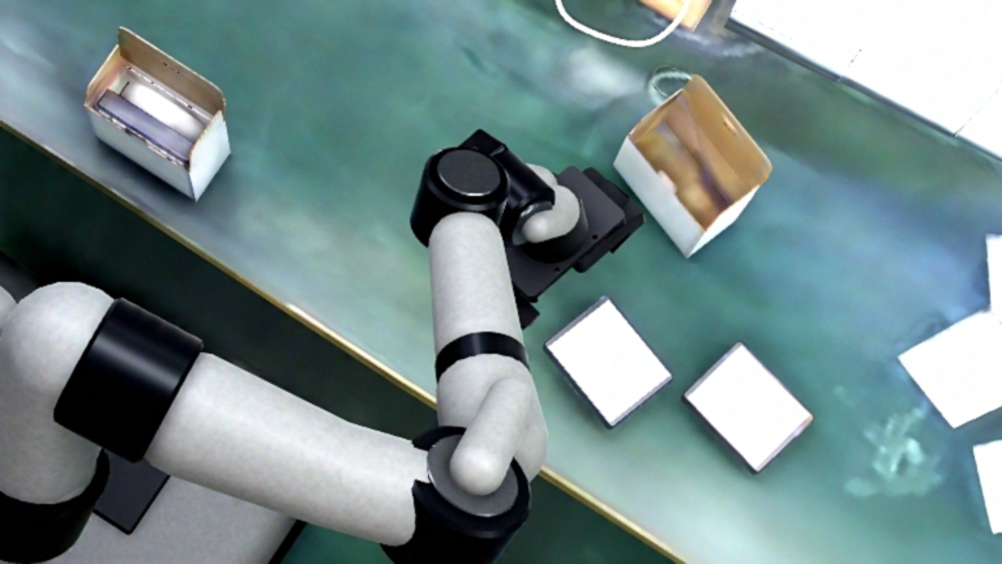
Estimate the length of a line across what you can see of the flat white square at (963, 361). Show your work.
Real size ≈ 8.1 cm
Endpoints: (945, 329), (991, 411)
Size in pixels = √((991 - 945)² + (411 - 329)²) = 94 px
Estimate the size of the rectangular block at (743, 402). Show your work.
Real size ≈ 8.3 cm
Endpoints: (713, 372), (782, 441)
Size in pixels = √((782 - 713)² + (441 - 372)²) = 98 px
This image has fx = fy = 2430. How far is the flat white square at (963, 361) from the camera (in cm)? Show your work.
Distance = focal length × real size / size in pixels = 2430 × 8.1 / 94 = 209.4 cm
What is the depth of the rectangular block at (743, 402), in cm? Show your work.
Distance = focal length × real size / size in pixels = 2430 × 8.3 / 98 = 205.8 cm
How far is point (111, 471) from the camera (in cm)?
264.5
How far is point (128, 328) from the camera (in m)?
1.485
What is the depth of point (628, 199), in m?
1.929
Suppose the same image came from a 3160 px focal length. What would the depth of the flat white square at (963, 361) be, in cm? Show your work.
Distance = focal length × real size / size in pixels = 3160 × 8.1 / 94 = 272.3 cm
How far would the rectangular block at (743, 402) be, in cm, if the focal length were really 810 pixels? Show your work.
Distance = focal length × real size / size in pixels = 810 × 8.3 / 98 = 68.6 cm
